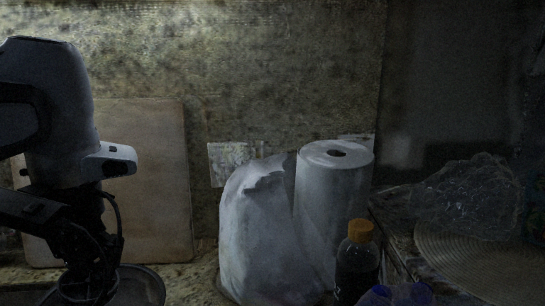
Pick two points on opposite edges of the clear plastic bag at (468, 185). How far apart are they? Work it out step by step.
Real span ≈ 16.2 cm
Edges: (460, 234), (474, 155)
Apparent span = √((474 − 460)² + (234 − 155)²) = 80 px
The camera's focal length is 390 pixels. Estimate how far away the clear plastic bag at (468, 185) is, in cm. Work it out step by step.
Depth = focal length × real span ÷ apparent span = 390 × 16.2 ÷ 80 = 79.0 cm
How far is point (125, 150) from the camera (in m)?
0.530
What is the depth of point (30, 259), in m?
0.872
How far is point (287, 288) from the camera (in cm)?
72.8
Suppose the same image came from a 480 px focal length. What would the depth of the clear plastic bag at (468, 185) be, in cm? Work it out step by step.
Depth = focal length × real span ÷ apparent span = 480 × 16.2 ÷ 80 = 97.2 cm
